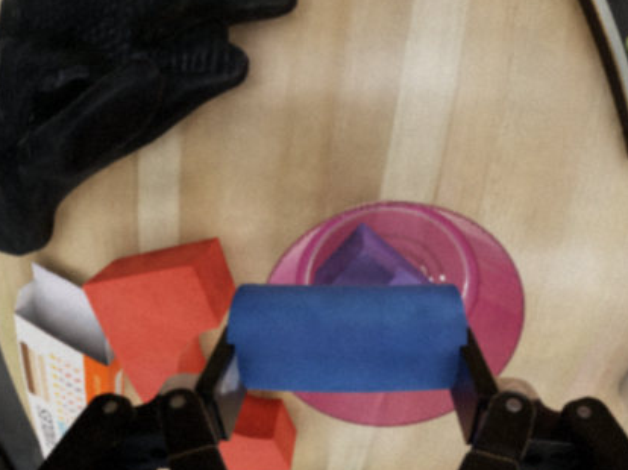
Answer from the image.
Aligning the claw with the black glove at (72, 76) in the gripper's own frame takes 11 centimeters to the left and 10 centimeters up.
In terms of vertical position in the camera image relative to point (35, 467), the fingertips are further up.
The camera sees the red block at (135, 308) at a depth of 18 centimeters.
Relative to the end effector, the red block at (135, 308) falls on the left.
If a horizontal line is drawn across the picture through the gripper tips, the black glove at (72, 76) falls above it.
